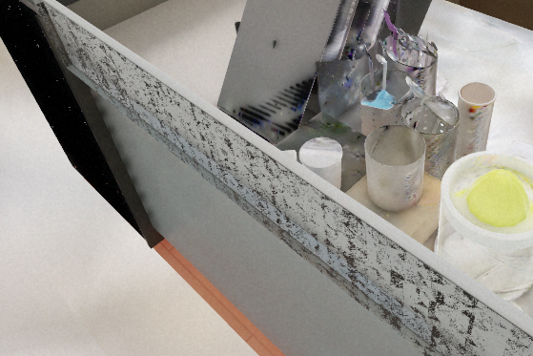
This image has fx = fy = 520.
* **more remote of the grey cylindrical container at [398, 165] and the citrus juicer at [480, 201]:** grey cylindrical container
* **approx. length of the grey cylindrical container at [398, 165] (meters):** 0.132
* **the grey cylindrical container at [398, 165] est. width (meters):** 0.084
